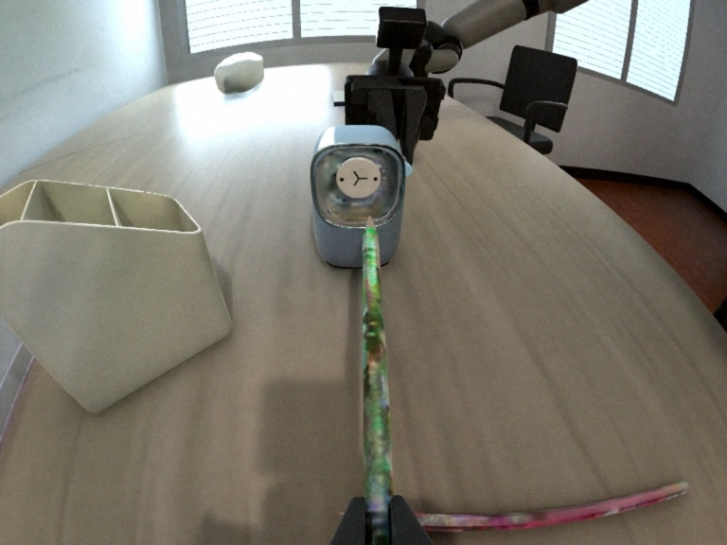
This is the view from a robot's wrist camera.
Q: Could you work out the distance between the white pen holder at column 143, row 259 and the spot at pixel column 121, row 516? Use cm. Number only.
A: 12.5
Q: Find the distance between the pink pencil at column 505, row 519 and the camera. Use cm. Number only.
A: 10.5
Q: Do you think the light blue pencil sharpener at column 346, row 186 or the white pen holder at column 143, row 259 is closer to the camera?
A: white pen holder
